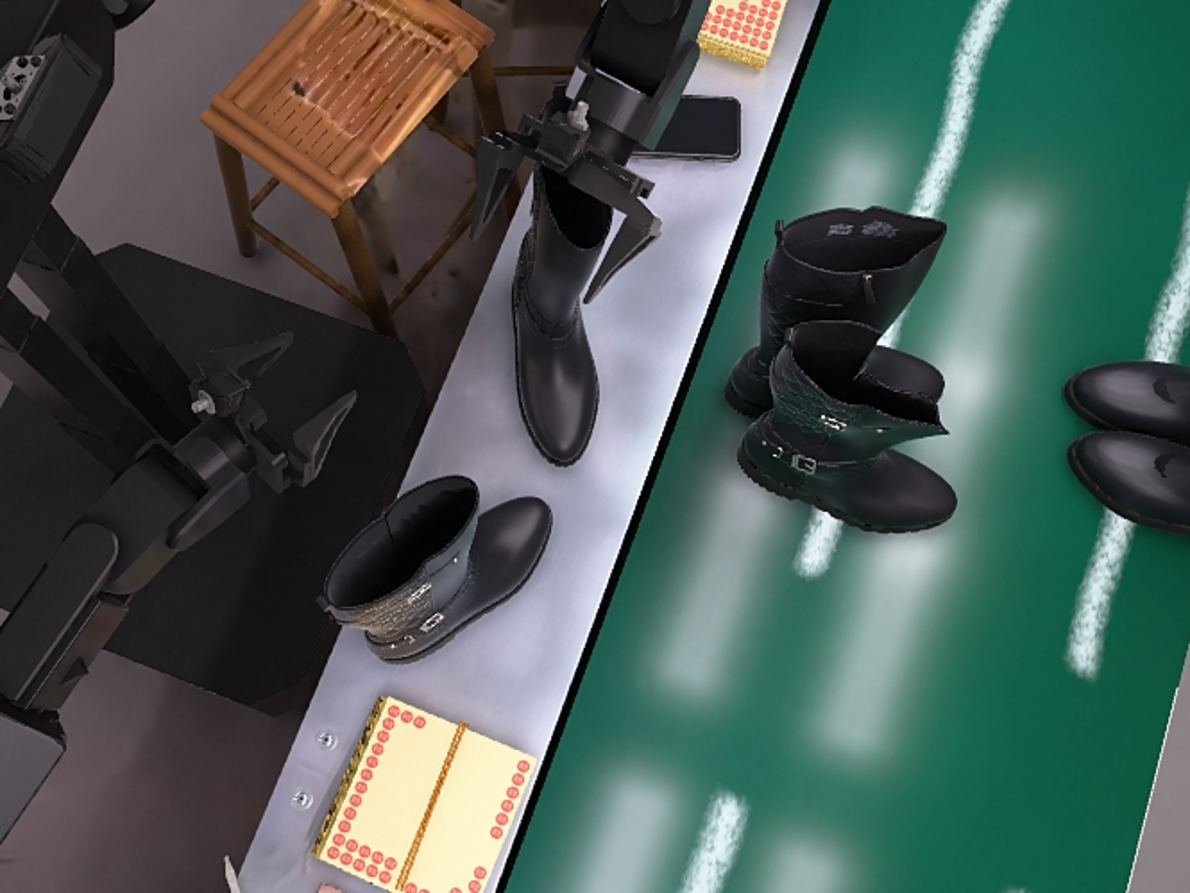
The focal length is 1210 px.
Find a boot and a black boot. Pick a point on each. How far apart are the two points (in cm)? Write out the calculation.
Boot: pixel (1119, 482), depth ≈ 127.0 cm
Black boot: pixel (432, 532), depth ≈ 107.4 cm
Gap in the image plane ≈ 71.2 cm
Depth gap = 127.0 − 107.4 = 19.6 cm
Distance = √(gap in the image plane² + depth gap²) = √(71.2² + 19.6²) = 73.8 cm
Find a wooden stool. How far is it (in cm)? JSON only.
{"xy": [297, 102], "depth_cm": 172.7}
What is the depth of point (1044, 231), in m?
1.389
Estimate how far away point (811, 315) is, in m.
1.092
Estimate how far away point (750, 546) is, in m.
1.300
